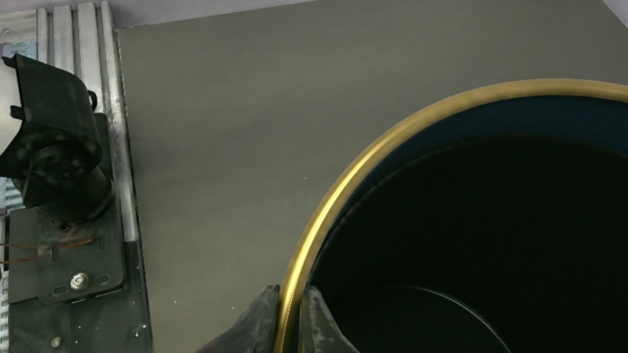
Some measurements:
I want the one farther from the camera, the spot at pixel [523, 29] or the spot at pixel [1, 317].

The spot at pixel [523, 29]

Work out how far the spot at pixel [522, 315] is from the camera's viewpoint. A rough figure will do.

36 centimeters

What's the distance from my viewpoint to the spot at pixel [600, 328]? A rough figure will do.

29 centimeters

